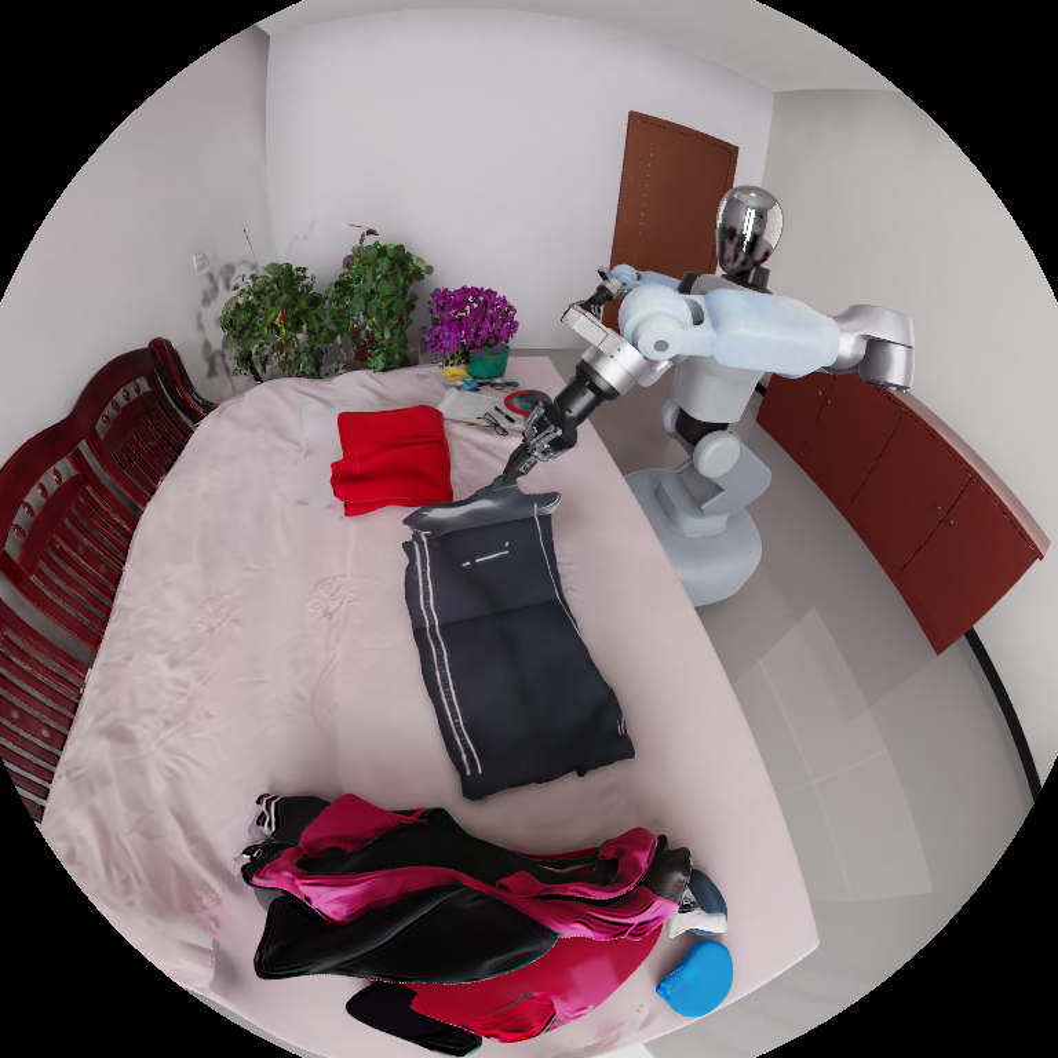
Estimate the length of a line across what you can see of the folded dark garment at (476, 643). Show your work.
True size ~ 28.7 cm
Opposite edges: (420, 660), (574, 616)
Apparent size = sqrt((574 - 420)**2 + (660 - 616)**2) = 160 px
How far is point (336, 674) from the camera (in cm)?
61.6
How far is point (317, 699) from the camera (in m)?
0.580
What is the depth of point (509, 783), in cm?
49.8
